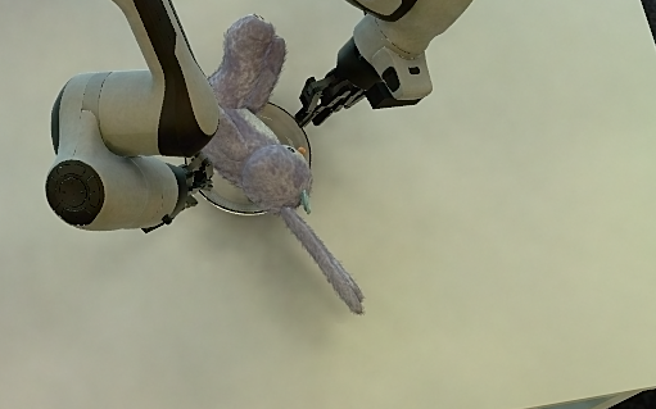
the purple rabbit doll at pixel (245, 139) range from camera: 1.37 m
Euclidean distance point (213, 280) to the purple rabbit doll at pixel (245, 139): 0.20 m
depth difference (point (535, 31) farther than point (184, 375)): 0.27 m
